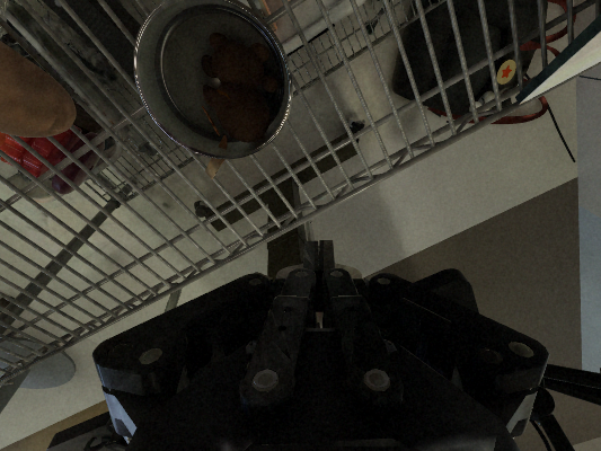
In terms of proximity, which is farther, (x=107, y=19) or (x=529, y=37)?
(x=107, y=19)

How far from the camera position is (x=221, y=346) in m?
0.108

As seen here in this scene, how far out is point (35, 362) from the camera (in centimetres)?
37.8

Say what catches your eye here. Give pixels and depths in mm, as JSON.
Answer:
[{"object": "brown plush toy", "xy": [229, 64], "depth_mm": 192}]

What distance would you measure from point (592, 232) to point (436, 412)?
5.376 ft

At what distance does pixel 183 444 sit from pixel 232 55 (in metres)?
0.198

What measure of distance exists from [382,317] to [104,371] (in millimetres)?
90

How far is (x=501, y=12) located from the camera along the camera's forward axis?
708mm

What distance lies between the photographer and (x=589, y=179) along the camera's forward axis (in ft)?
3.479

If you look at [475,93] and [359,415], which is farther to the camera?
[475,93]

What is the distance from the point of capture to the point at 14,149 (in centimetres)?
58.6

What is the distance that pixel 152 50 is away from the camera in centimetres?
20.0

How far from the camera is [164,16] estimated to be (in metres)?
0.183

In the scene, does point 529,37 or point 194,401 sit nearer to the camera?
point 194,401

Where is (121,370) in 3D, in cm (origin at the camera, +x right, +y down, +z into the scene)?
(-4.5, 3.7, 7.9)

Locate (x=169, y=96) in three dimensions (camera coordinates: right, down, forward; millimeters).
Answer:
(-94, -94, 224)

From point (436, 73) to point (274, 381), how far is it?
24.7cm

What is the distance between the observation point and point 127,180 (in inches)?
10.26
